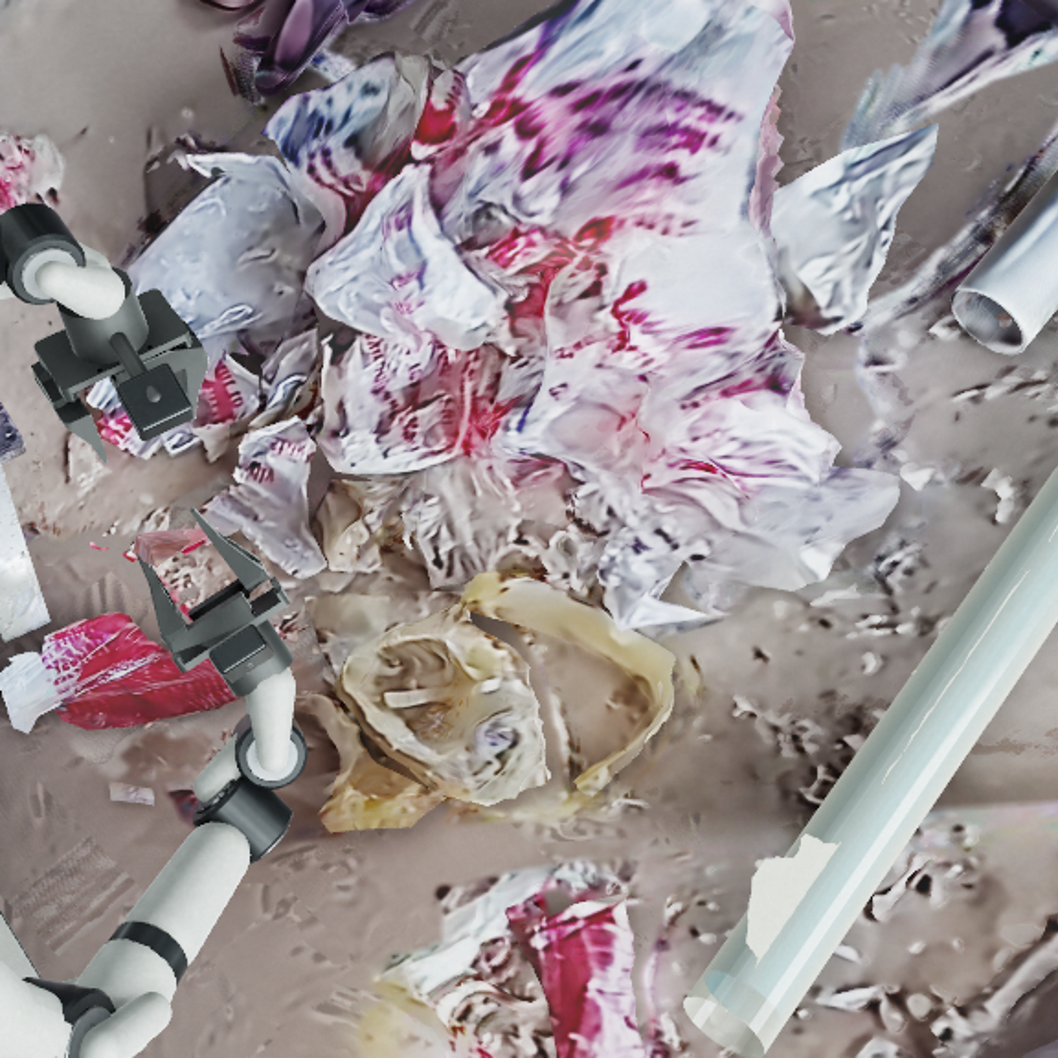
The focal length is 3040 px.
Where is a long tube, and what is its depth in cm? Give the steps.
Location: (765, 941)
Opposite edges: (872, 732), (947, 783)
Apparent span = √((947 - 872)² + (783 - 732)²) = 91 px
Physical span ≈ 8.1 cm
Depth = focal length × physical span / apparent span = 3040 × 8.1 / 91 = 270.6 cm
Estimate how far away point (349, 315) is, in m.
2.902
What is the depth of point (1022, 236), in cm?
300.7
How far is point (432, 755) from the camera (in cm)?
274.7
